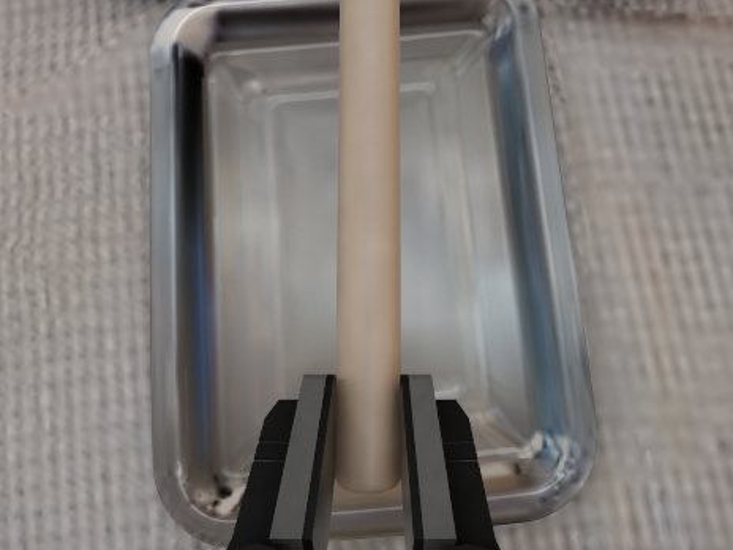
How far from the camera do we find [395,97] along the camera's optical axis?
0.11 metres

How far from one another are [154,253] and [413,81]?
0.498ft

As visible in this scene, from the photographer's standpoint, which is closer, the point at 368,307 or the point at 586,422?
the point at 368,307

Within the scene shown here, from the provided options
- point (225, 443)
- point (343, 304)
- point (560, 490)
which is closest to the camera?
point (343, 304)

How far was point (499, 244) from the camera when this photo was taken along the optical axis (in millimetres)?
225

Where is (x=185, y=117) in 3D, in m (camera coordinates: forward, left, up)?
(0.224, 0.086, 0.075)

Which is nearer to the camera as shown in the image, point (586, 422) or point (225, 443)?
point (586, 422)

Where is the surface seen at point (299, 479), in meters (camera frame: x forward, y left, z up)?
(0.079, 0.011, -0.035)

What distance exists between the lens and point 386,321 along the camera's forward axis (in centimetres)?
10.4

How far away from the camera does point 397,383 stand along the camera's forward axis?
0.10 metres

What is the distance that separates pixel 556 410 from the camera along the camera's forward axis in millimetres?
201

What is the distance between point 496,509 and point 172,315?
161mm

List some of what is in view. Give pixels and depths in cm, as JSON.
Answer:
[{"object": "wooden drumstick", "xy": [364, 229], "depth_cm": 10.6}]

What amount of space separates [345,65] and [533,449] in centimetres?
18.3

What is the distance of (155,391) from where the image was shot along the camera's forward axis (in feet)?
0.66

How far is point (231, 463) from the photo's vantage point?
214mm

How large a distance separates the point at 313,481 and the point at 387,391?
0.096 feet

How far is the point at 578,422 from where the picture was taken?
0.639ft
